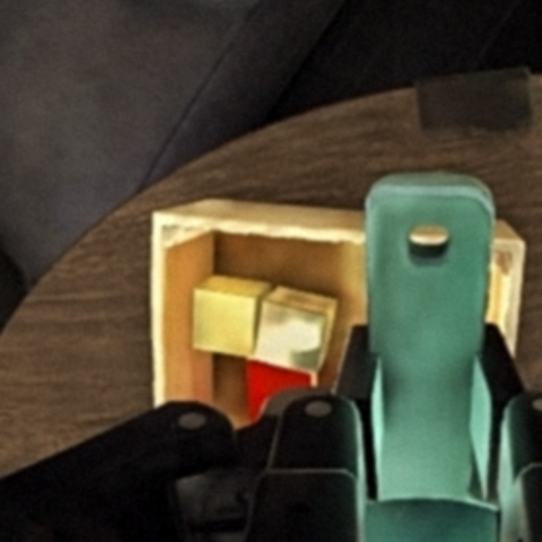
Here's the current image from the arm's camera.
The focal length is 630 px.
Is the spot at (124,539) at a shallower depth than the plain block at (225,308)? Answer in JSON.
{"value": true}
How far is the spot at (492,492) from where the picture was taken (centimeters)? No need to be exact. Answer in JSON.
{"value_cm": 10}
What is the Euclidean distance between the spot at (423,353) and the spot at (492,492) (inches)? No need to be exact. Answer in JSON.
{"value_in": 1}
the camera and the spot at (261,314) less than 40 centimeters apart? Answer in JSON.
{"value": true}
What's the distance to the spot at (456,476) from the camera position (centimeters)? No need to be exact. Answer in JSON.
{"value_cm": 14}
